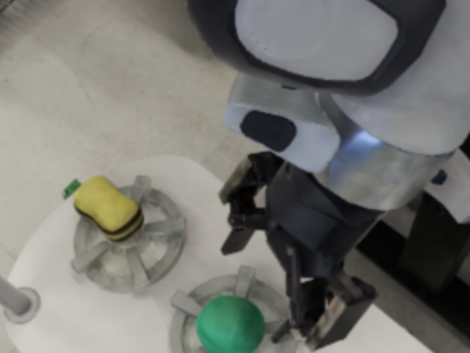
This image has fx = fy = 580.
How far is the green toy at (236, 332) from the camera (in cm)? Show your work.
Actual span ≈ 6.3 cm
Opposite edges: (207, 303), (254, 350)
Span in the image = √((254 − 207)² + (350 − 303)²) = 66 px
Depth = focal length × actual span ÷ span in the image = 580 × 6.3 ÷ 66 = 55.4 cm
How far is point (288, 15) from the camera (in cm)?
24.1
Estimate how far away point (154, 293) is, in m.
0.644
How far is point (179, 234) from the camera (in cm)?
64.6
